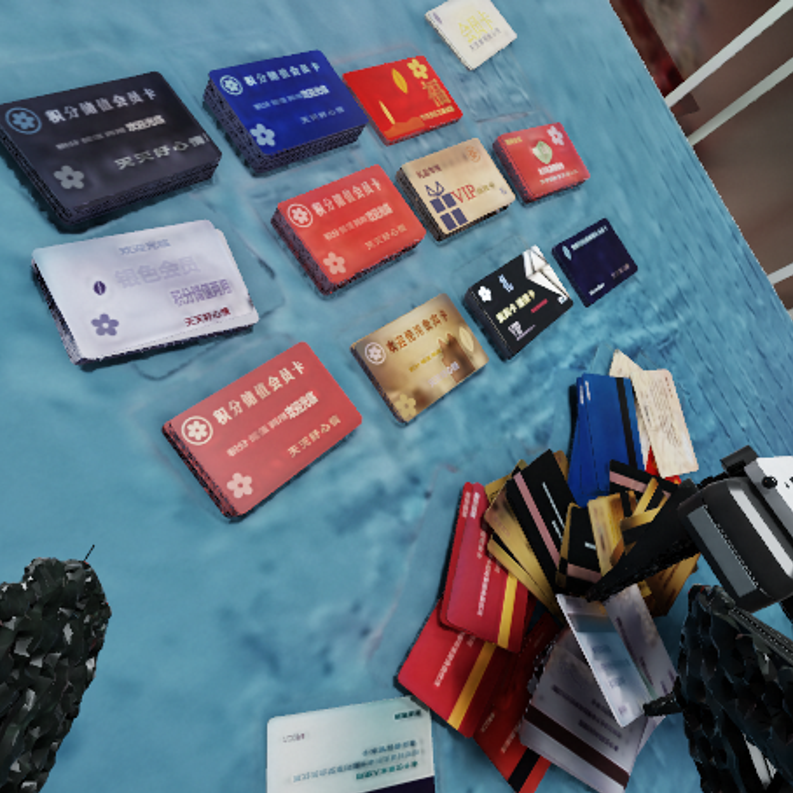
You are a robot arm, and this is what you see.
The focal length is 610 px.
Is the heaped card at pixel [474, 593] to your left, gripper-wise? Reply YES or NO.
NO.
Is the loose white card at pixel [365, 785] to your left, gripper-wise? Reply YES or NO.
YES.
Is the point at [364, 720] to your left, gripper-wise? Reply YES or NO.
YES.
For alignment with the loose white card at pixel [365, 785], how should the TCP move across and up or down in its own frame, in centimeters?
Left 2.4 centimeters, down 21.7 centimeters.
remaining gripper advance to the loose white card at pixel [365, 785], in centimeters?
Roughly 10.0 centimeters.
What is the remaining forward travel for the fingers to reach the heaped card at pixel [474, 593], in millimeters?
Roughly 181 millimeters.
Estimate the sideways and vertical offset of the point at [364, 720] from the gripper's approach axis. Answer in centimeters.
Left 2.6 centimeters, down 19.8 centimeters.
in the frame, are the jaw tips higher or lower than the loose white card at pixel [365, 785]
Higher.
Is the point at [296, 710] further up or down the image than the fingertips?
Down.
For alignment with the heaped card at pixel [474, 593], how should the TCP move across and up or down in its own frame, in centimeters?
Right 3.1 centimeters, down 17.5 centimeters.
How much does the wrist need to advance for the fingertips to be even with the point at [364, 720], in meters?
Roughly 0.120 meters.
